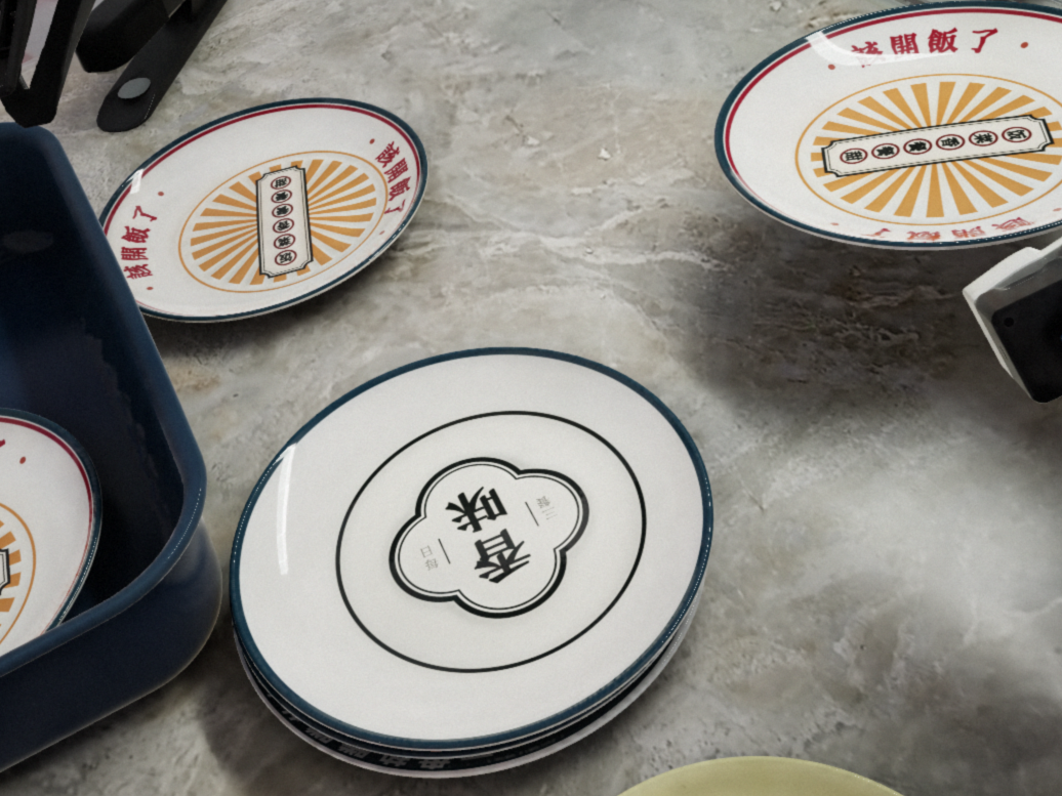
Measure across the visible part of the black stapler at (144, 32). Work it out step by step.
Real span ≈ 6.7 cm
Opposite edges: (100, 3), (187, 60)
Apparent span = √((187 - 100)² + (60 - 3)²) = 104 px
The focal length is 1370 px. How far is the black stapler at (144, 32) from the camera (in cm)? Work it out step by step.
Distance from the camera = focal length × real span / apparent span = 1370 × 6.7 / 104 = 88.3 cm
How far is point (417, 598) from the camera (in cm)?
49.5
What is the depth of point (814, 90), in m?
0.610
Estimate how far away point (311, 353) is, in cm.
63.7
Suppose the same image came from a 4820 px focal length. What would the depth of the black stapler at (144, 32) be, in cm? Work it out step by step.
Distance from the camera = focal length × real span / apparent span = 4820 × 6.7 / 104 = 310.5 cm
